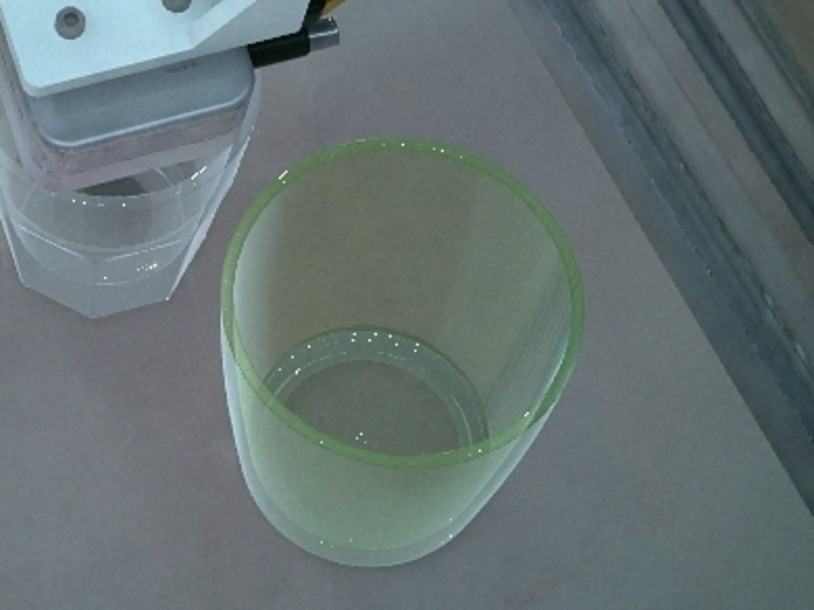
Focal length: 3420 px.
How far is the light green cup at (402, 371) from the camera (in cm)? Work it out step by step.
Actual size: about 9.4 cm
Opposite edges: (402, 137), (402, 561)
Apparent size = 561 - 137 = 424 px
Distance from the camera = focal length * actual size / apparent size = 3420 * 9.4 / 424 = 75.8 cm
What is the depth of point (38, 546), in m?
0.753
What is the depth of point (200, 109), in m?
0.610
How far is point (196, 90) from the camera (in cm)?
61.1
